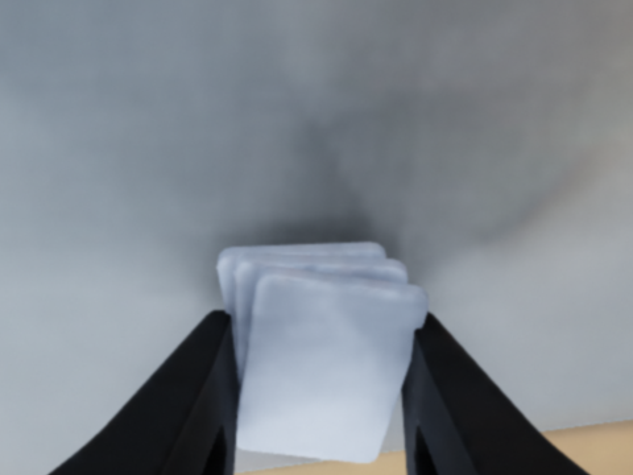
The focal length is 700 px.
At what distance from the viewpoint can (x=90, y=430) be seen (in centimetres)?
12.3

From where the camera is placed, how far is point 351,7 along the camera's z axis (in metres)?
0.081

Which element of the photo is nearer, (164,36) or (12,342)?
(164,36)

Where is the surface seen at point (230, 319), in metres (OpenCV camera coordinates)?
(-0.011, 0.011, 0.090)

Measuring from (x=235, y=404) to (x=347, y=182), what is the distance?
0.111 ft

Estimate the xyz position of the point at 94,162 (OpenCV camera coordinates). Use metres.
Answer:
(-0.029, -0.010, 0.093)

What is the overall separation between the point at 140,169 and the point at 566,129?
0.056 metres

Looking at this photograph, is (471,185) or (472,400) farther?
(471,185)

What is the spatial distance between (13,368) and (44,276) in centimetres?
2.1

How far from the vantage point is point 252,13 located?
0.267 feet

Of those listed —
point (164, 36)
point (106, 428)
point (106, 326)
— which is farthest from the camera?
point (106, 326)

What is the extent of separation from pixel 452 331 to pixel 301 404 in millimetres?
30

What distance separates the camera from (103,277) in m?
0.104

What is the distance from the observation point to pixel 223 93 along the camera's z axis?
0.087m

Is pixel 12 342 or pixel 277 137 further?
pixel 12 342

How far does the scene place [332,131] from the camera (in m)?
0.090

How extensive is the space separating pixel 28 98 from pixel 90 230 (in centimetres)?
2.0

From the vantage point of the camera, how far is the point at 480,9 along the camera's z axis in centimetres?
8.2

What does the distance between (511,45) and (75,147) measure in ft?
0.185

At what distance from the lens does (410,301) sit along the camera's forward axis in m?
0.083

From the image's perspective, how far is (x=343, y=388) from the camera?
0.092 metres

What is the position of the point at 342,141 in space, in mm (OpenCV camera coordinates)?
(3, -13, 91)

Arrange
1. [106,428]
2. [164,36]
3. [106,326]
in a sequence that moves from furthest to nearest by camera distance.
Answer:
[106,326] > [164,36] > [106,428]
